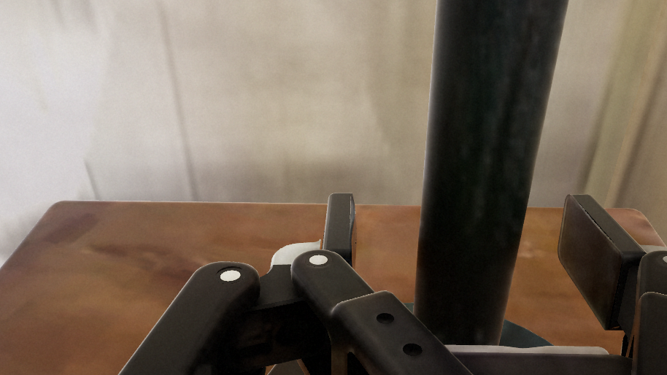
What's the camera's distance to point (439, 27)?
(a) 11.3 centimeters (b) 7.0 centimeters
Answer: (a)
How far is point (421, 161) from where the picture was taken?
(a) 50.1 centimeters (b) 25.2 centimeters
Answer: (a)
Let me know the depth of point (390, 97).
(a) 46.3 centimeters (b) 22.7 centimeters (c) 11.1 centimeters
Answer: (a)
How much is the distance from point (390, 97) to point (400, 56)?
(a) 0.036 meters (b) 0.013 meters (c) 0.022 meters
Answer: (a)
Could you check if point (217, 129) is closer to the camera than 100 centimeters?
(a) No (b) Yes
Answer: (b)
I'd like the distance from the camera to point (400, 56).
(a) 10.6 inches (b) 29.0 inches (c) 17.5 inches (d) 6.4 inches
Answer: (c)
